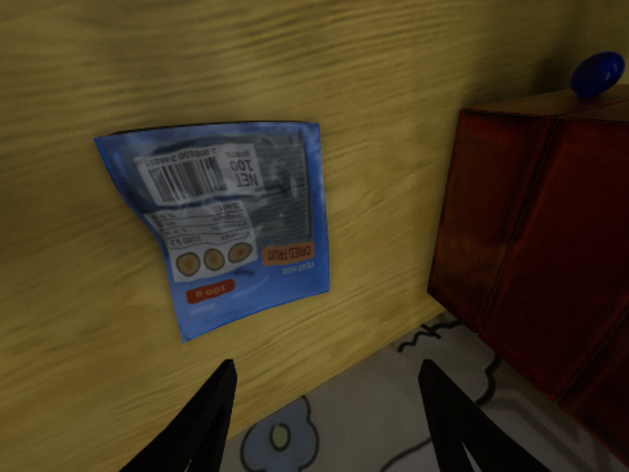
[request] How far away from the viewer does the blue food package at (x=229, y=268) sit (centimetres)? Round it. Just the number.
[reply] 19
[request] For a two-finger grasp, how wide is the blue food package at (x=229, y=268) (centimetres)? Round it. Just the number.
[reply] 12
